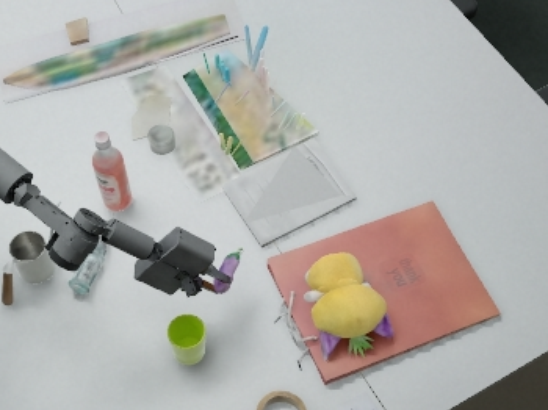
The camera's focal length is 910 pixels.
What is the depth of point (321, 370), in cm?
175.7
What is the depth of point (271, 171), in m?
2.011
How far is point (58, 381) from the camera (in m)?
1.754
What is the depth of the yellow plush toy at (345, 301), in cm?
178.5
